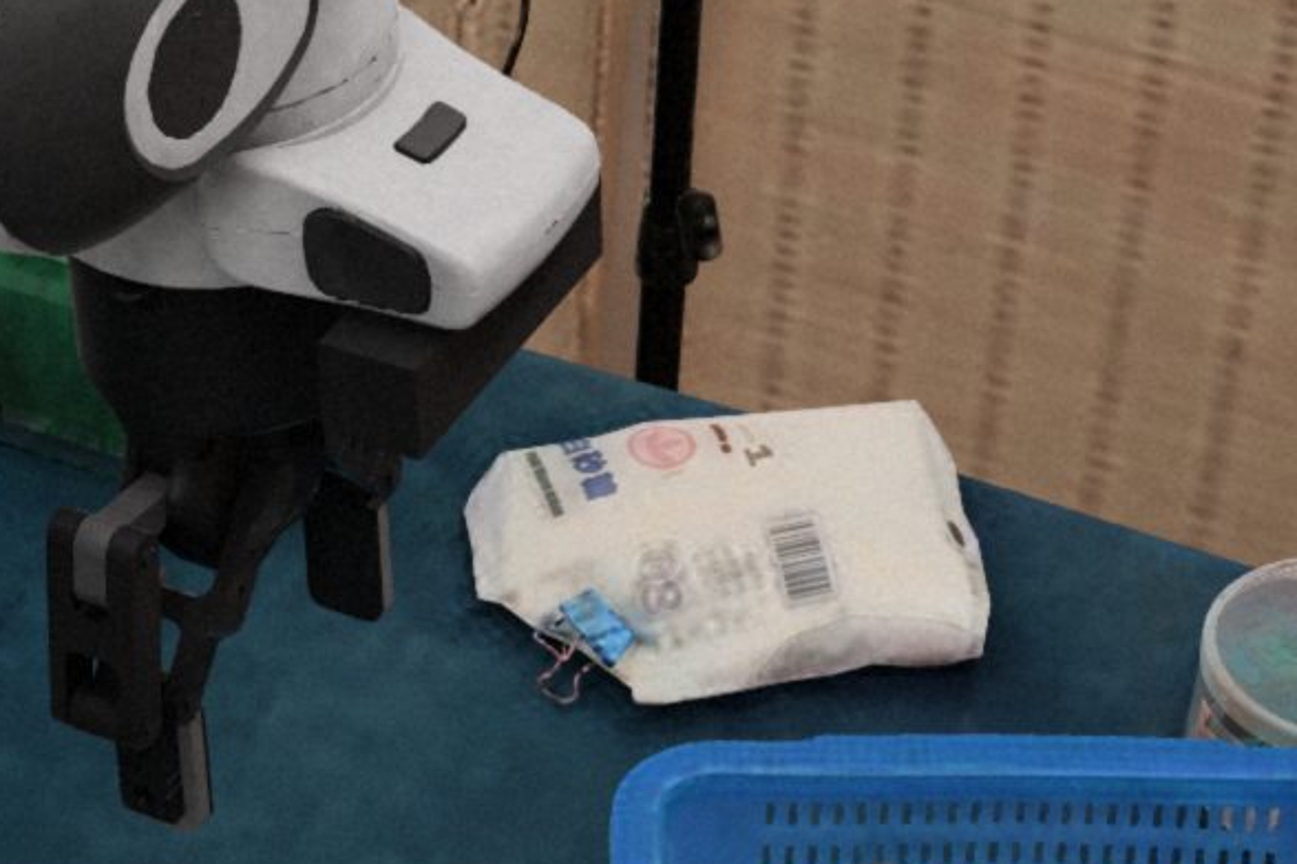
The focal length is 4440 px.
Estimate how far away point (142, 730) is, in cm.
105.8
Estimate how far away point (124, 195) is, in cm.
90.2
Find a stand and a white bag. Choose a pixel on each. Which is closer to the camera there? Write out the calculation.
Stand: at (663, 228), depth: about 198.0 cm
White bag: at (692, 562), depth: about 160.8 cm
Depths: 160.8 < 198.0
Answer: white bag
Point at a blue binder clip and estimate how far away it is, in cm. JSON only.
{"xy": [593, 610], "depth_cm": 160.2}
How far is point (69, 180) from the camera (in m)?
0.891
